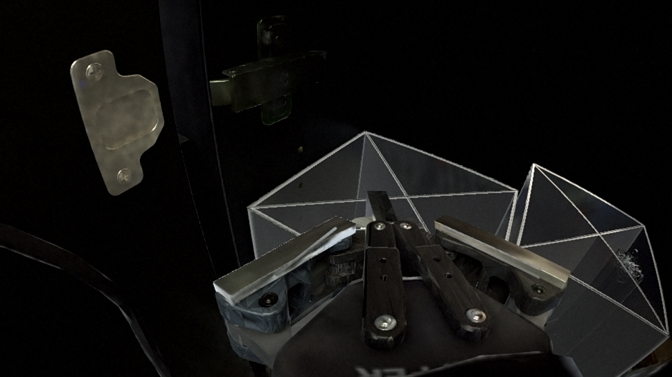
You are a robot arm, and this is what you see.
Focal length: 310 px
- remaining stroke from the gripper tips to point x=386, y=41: 139 mm
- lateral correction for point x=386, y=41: Right by 29 mm
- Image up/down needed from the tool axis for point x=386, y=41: Up
